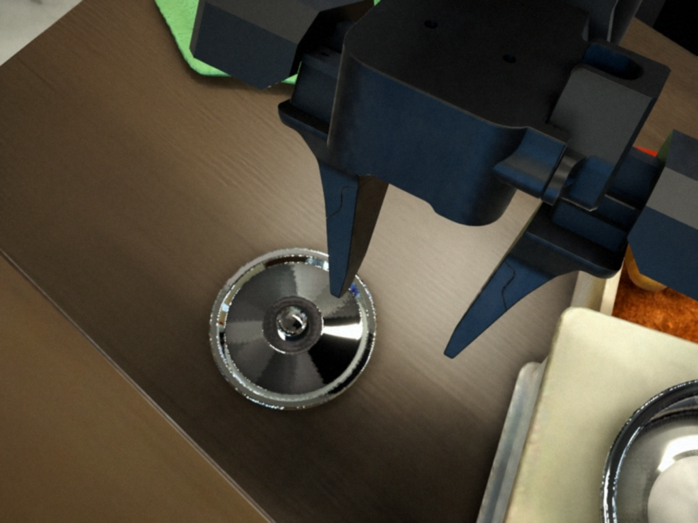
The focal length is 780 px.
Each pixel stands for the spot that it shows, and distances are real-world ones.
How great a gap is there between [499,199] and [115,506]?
0.203m

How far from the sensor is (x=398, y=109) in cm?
17.0

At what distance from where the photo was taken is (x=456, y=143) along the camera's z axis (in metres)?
0.168

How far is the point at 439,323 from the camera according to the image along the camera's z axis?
45.5 cm

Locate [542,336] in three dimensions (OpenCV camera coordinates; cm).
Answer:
(11.2, 4.3, 45.0)

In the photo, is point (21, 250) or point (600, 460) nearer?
point (600, 460)

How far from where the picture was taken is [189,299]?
46.5 cm

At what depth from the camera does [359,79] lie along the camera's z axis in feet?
0.557

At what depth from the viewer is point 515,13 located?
0.619 feet

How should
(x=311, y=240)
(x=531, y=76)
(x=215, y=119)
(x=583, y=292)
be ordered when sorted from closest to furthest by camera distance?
(x=531, y=76) < (x=583, y=292) < (x=311, y=240) < (x=215, y=119)

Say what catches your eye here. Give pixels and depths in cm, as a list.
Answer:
- metal pot lid (263, 356): 44.7 cm

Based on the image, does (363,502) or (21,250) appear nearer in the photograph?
(363,502)

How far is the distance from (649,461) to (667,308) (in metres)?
0.101

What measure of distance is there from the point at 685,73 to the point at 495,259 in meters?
0.187

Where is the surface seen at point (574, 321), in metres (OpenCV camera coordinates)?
(0.098, 0.026, 0.336)

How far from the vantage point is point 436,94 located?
0.537ft

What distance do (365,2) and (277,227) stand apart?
0.760ft

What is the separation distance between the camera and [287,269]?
0.469 m
